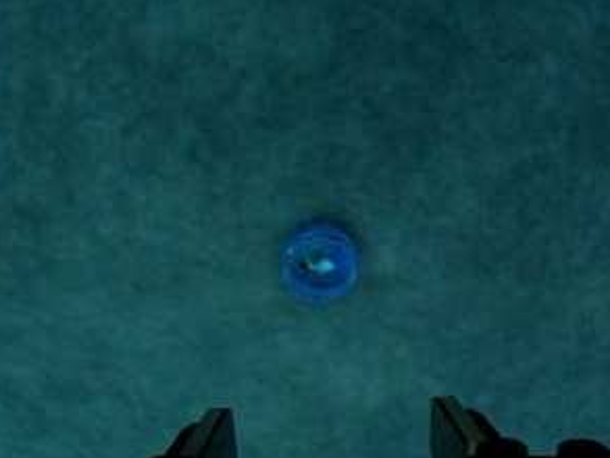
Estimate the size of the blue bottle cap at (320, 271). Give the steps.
Actual size ≈ 3.3 cm
Opposite edges: (320, 224), (320, 301)
Apparent size = 301 - 224 = 77 px
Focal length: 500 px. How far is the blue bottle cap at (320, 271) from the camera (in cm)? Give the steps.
Distance = focal length × actual size / apparent size = 500 × 3.3 / 77 = 21.4 cm
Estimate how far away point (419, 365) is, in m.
0.238
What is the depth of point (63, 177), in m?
0.189
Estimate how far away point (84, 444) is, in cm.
26.9
